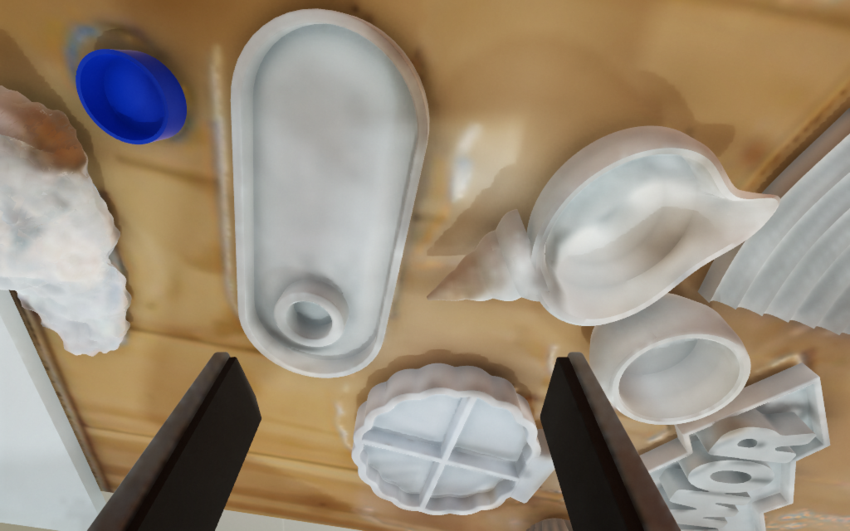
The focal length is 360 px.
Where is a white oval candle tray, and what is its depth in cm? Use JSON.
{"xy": [361, 148], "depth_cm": 13.7}
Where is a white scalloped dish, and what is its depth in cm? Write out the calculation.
Pixel: (494, 436)
Edge pixels: (352, 459), (534, 421)
Span in the image = √((534 − 352)² + (459 − 421)²) = 186 px
Physical span ≈ 10.4 cm
Depth = focal length × physical span ÷ span in the image = 360 × 10.4 ÷ 186 = 20.1 cm
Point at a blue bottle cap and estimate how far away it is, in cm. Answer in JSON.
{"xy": [117, 85], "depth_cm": 13.3}
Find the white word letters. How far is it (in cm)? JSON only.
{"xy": [724, 485], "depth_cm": 20.4}
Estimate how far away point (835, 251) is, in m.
0.14
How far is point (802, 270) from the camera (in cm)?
15.1
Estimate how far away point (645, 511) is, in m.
0.07
